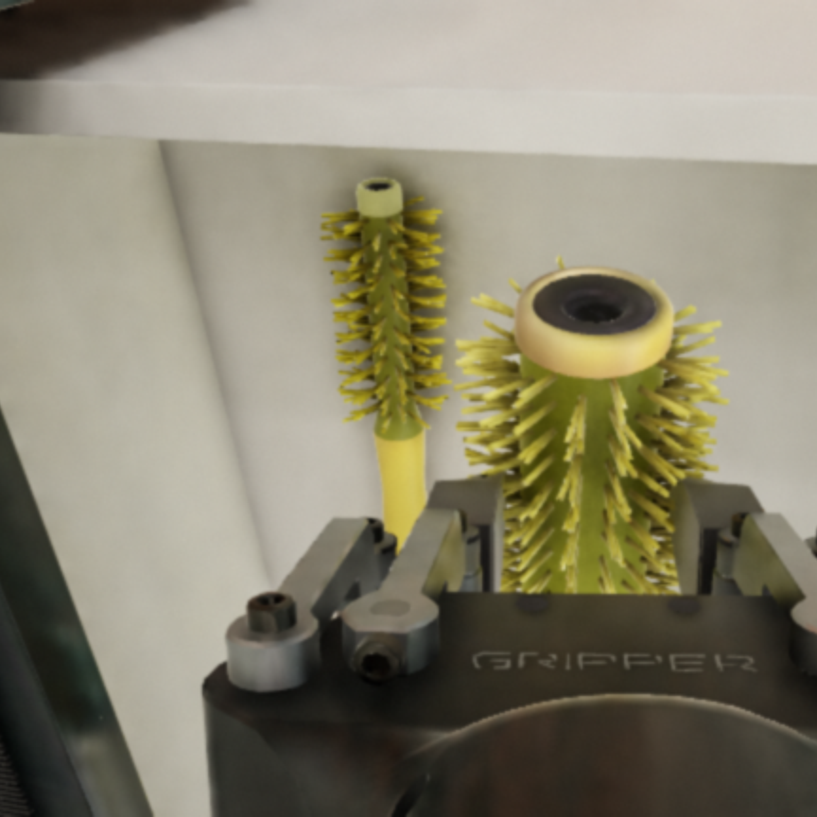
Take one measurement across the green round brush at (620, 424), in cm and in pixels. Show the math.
True size ~ 5.2 cm
Edge pixels: (458, 424), (714, 424)
Apparent size = 714 - 458 = 256 px
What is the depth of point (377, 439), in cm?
36.7
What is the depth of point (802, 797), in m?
0.084
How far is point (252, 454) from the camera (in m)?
0.421
